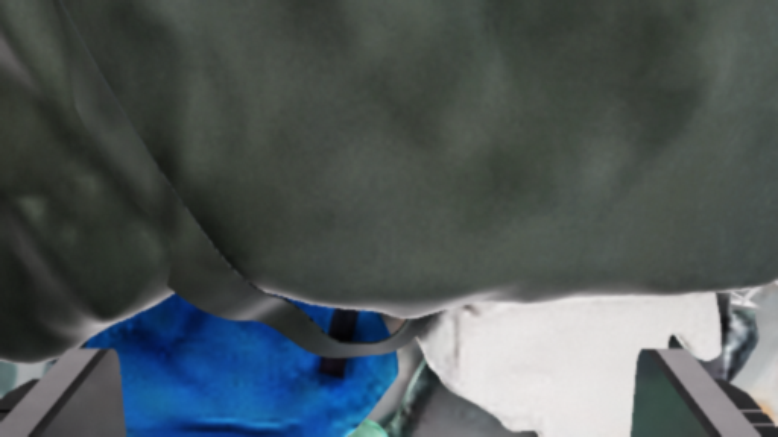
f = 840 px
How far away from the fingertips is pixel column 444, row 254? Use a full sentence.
The separation between the fingertips and pixel column 444, row 254 measures 119 mm.
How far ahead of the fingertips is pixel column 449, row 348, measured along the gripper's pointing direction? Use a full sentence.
Projected onto the approach axis, the distance from the fingertips to pixel column 449, row 348 comes to 163 mm.
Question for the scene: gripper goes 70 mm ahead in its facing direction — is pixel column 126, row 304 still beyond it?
Yes
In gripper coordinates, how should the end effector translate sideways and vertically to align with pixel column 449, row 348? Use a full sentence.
The sideways and vertical offset from the gripper's axis to pixel column 449, row 348 is 25 mm to the right and 64 mm down.
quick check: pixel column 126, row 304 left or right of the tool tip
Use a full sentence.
For alignment with pixel column 126, row 304, the direction of travel is left.
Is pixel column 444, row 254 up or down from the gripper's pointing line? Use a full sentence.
In gripper coordinates, the vertical direction toward pixel column 444, row 254 is down.
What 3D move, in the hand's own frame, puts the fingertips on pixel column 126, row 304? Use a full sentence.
Using the gripper's own axes, the move from the fingertips to pixel column 126, row 304 is 78 mm to the left, 25 mm down and 108 mm forward.
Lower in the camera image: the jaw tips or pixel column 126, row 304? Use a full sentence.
The jaw tips are lower in the camera image.
